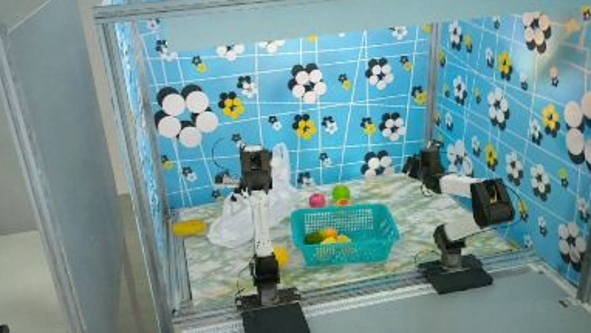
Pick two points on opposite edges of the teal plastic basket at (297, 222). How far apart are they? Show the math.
Actual size: about 36.0 cm
Edge pixels: (292, 238), (399, 230)
Size in pixels = sqrt((399 - 292)^2 + (238 - 230)^2) = 107 px
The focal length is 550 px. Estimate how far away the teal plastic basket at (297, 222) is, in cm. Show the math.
Depth = focal length * actual size / size in pixels = 550 * 36.0 / 107 = 185.0 cm
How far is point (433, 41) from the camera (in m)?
2.296
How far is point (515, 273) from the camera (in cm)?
178.2
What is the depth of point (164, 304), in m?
1.328
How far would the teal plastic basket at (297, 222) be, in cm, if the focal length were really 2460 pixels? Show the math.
Depth = focal length * actual size / size in pixels = 2460 * 36.0 / 107 = 827.7 cm
